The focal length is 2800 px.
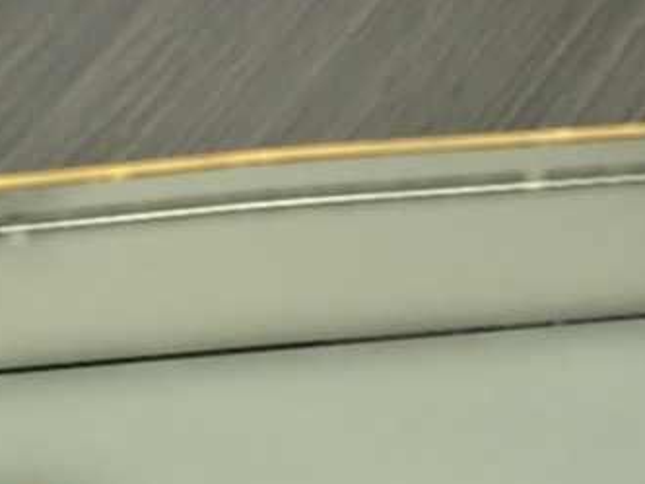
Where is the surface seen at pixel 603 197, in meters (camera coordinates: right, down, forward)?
(0.042, -0.007, 0.420)

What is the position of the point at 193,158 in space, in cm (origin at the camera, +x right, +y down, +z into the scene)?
(-1.8, -1.2, 39.3)

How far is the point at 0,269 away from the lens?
0.408 metres

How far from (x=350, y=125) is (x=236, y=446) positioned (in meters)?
0.071

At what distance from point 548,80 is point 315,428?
0.285 ft

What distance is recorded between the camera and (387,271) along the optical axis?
0.427m

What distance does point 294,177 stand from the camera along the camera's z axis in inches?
15.86

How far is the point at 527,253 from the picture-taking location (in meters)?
0.429

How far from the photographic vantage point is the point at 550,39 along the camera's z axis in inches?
19.24

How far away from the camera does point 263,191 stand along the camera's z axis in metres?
0.407

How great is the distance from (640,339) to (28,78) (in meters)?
0.112

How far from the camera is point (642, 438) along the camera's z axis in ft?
1.431

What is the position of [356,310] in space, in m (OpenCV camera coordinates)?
(0.005, 0.011, 0.434)

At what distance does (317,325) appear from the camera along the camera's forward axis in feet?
1.430

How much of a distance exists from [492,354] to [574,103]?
0.059 m

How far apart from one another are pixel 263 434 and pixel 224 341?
1.6 cm

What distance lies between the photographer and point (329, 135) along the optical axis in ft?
1.549
